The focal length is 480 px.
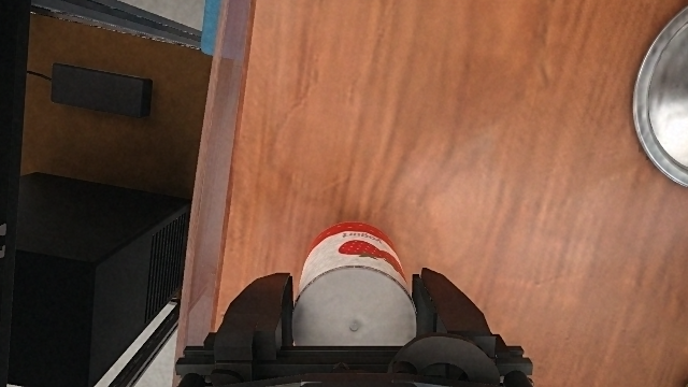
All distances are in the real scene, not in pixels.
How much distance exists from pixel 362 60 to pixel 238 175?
0.277 ft

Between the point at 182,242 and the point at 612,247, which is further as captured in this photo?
the point at 182,242

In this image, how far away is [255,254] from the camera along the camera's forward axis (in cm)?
25.1

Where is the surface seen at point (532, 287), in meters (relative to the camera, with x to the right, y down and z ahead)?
(0.099, 0.050, 0.250)

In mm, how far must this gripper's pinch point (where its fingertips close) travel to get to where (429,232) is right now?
79

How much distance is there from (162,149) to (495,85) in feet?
2.130

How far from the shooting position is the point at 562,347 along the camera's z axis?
257mm

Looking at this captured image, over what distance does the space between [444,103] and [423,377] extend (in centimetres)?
14.8

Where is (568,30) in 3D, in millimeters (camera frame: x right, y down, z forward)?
(105, -76, 222)

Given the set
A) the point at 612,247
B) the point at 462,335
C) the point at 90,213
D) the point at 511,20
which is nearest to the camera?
the point at 462,335

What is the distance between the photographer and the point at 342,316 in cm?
16.4

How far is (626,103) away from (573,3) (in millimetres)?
54

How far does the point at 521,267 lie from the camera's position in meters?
0.248

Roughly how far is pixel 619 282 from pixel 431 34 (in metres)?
0.161

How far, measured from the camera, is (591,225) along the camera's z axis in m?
0.242

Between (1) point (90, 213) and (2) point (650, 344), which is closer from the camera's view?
(2) point (650, 344)

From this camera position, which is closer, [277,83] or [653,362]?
[277,83]

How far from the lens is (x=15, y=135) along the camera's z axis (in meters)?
0.257

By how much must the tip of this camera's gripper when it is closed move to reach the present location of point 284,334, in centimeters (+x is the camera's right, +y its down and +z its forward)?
(-2.2, 0.2, -3.4)

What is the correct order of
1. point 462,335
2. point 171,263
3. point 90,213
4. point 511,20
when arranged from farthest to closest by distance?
1. point 171,263
2. point 90,213
3. point 511,20
4. point 462,335

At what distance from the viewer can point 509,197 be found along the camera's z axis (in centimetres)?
24.0

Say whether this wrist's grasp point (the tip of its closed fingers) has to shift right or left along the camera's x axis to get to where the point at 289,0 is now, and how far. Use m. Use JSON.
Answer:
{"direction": "left", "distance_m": 0.029}

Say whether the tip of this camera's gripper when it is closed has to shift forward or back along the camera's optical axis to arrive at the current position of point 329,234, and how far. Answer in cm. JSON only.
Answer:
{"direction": "forward", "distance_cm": 2.5}

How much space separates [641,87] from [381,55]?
4.82 inches

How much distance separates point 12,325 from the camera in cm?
50.6

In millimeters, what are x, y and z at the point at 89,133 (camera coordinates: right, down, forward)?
(-408, -96, 763)

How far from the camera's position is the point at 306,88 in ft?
0.759
